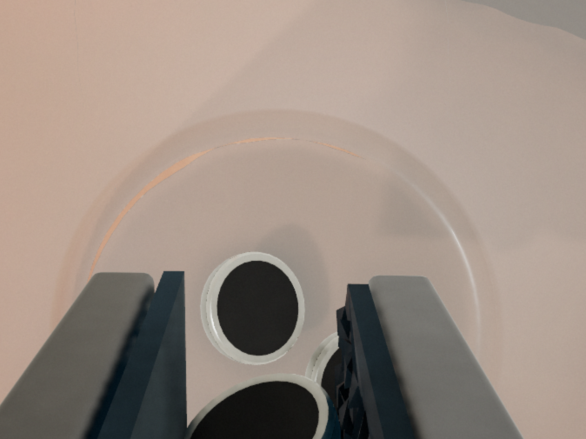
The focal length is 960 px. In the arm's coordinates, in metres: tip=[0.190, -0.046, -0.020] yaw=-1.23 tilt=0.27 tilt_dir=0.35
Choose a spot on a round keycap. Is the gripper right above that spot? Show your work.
Round keycap: pixel (244, 289)
Spot straight below the gripper: (265, 329)
Offset right in the picture ≈ -0.003 m
Offset up in the picture ≈ 0.006 m
Picture right, in the arm's axes = (cos(yaw), sin(yaw)) = (cos(-1.23), sin(-1.23)) = (0.334, -0.942)
Picture up, in the arm's axes = (-sin(yaw), cos(yaw)) = (0.942, 0.334)
Move = offset right * picture right + offset up * picture up = -0.003 * (0.334, -0.942) + 0.006 * (0.942, 0.334) = (0.005, 0.005) m
Target = tip + move = (0.190, -0.046) + (0.005, 0.005) = (0.195, -0.041) m
Length of the move = sqrt(0.005^2 + 0.005^2) = 0.007 m
Lined up (within 0.02 m)? 0.007 < 0.02, so yes
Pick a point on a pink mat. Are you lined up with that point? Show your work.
Pink mat: pixel (168, 173)
Spot straight below the gripper: (265, 329)
Offset right in the picture ≈ -0.015 m
Offset up in the picture ≈ 0.023 m
Picture right, in the arm's axes = (cos(yaw), sin(yaw)) = (cos(-1.23), sin(-1.23)) = (0.334, -0.942)
Picture up, in the arm's axes = (-sin(yaw), cos(yaw)) = (0.942, 0.334)
Move = offset right * picture right + offset up * picture up = -0.015 * (0.334, -0.942) + 0.023 * (0.942, 0.334) = (0.017, 0.022) m
Target = tip + move = (0.190, -0.046) + (0.017, 0.022) = (0.207, -0.024) m
Length of the move = sqrt(0.017^2 + 0.022^2) = 0.028 m
Lined up (within 0.02 m)? 0.028 >= 0.02, so no
